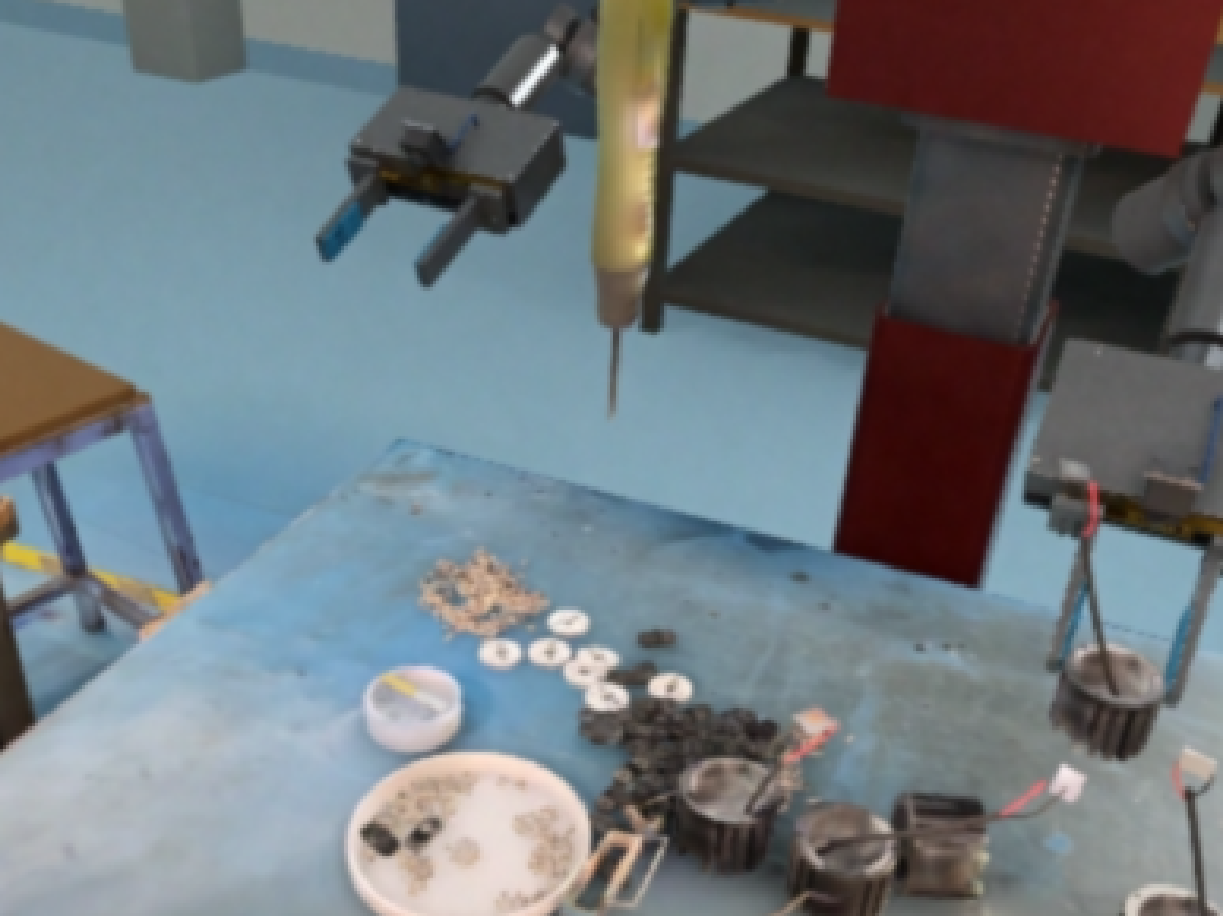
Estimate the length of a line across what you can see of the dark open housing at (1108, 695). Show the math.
Real span ≈ 6.1 cm
Edge pixels: (1088, 757), (1124, 647)
Span in pixels = sqrt((1124 - 1088)^2 + (757 - 647)^2) = 116 px
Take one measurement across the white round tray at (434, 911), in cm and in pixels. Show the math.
Real span ≈ 11.8 cm
Edge pixels: (347, 844), (590, 844)
Span in pixels = 590 - 347 = 243 px
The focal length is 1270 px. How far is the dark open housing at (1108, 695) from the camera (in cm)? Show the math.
Distance = focal length * real span / span in pixels = 1270 * 6.1 / 116 = 66.8 cm
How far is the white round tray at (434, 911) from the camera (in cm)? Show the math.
Distance = focal length * real span / span in pixels = 1270 * 11.8 / 243 = 61.7 cm
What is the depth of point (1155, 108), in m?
0.885
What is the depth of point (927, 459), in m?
1.099
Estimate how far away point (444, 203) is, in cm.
98.8
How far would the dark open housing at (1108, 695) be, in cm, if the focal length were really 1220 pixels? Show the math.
Distance = focal length * real span / span in pixels = 1220 * 6.1 / 116 = 64.2 cm
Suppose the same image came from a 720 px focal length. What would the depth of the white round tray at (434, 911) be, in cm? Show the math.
Distance = focal length * real span / span in pixels = 720 * 11.8 / 243 = 35.0 cm
